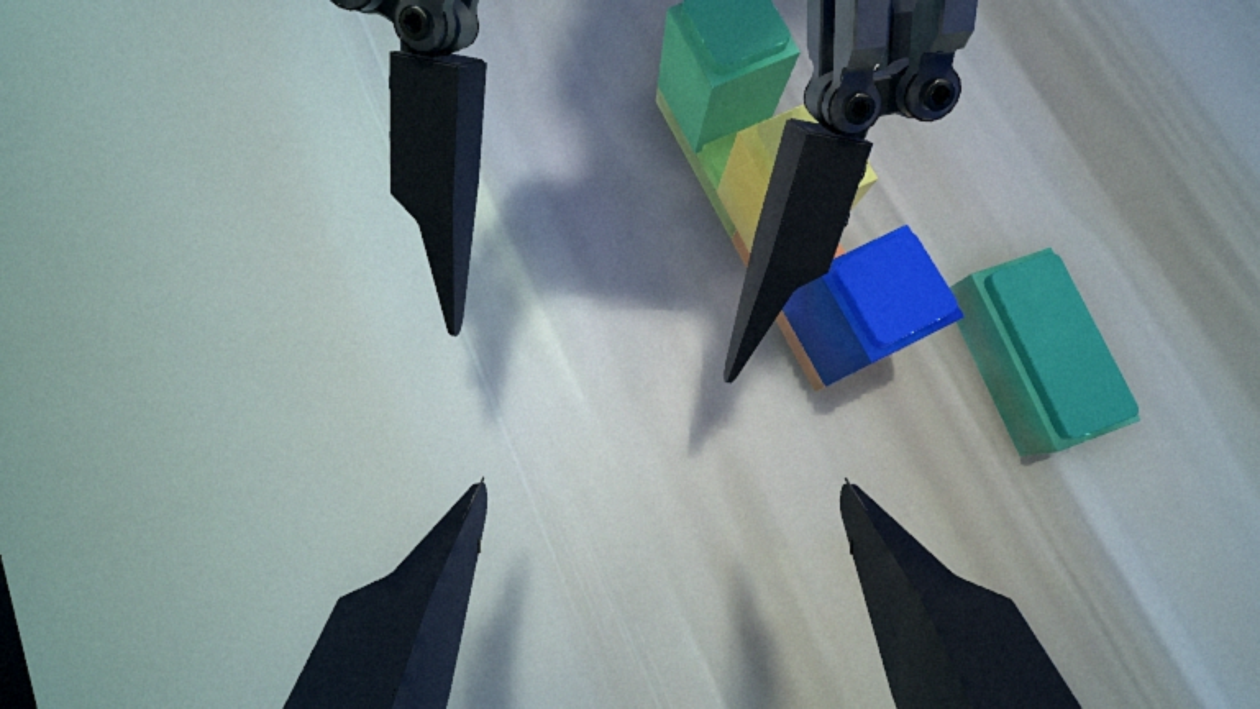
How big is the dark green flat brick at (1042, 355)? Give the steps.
True span ≈ 6.2 cm
Edge pixels: (999, 264), (1083, 441)
Apparent span = √((1083 − 999)² + (441 − 264)²) = 196 px
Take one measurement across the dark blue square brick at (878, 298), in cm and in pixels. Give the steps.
True span ≈ 4.9 cm
Edge pixels: (799, 338), (937, 269)
Apparent span = √((937 − 799)² + (338 − 269)²) = 154 px
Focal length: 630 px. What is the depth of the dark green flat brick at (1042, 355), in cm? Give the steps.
Distance = focal length × true span / apparent span = 630 × 6.2 / 196 = 19.9 cm
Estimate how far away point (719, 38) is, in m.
0.192
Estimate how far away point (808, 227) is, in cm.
12.4
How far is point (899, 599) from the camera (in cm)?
9.2
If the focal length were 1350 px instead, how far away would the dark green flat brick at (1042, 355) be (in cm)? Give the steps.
Distance = focal length × true span / apparent span = 1350 × 6.2 / 196 = 42.7 cm
